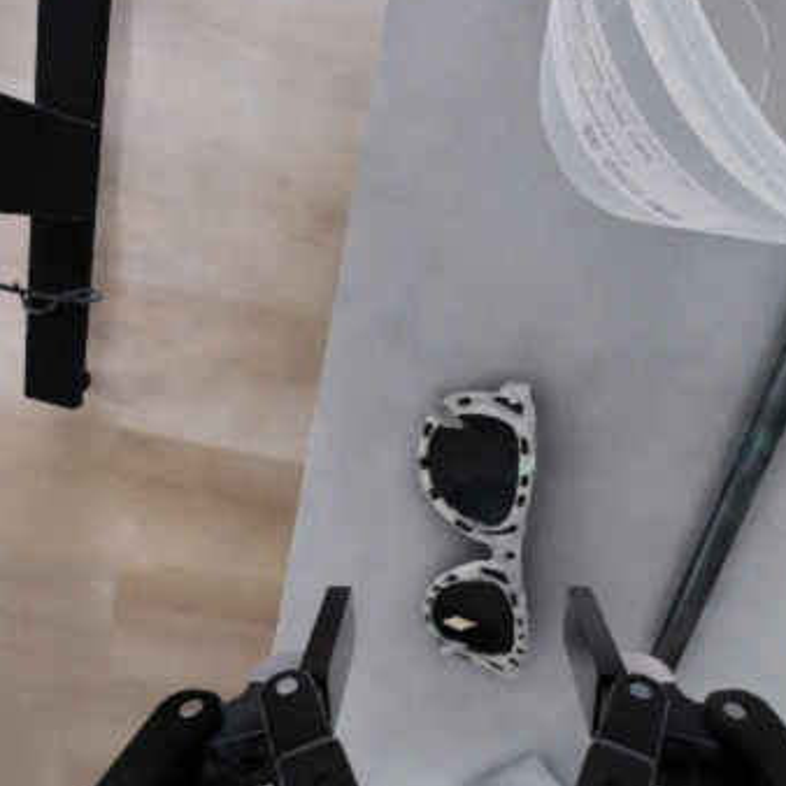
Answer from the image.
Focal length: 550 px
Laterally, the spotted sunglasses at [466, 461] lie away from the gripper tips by 0.003 m to the right.
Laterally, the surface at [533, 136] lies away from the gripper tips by 0.024 m to the right.
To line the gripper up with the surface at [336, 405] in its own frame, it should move 0.045 m to the left and 0.052 m up.
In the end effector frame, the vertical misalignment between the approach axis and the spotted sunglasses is 0.035 m up.
